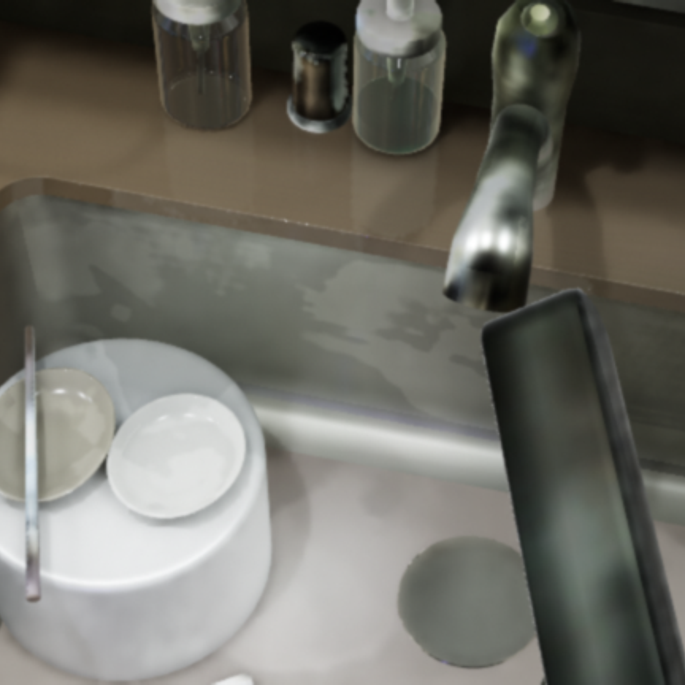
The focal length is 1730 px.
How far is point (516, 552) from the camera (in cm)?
130.8
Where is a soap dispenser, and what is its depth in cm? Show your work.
Pixel: (205, 100)
Endpoints: (157, 66), (250, 61)
Size in the image = √((250 - 157)² + (66 - 61)²) = 93 px
Physical size ≈ 6.4 cm
Depth = focal length · physical size / size in the image = 1730 · 6.4 / 93 = 119.1 cm
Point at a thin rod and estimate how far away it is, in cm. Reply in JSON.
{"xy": [34, 589], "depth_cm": 107.8}
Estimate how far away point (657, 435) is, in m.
1.33
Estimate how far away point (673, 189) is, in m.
1.25
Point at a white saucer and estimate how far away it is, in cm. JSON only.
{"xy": [203, 446], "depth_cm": 118.3}
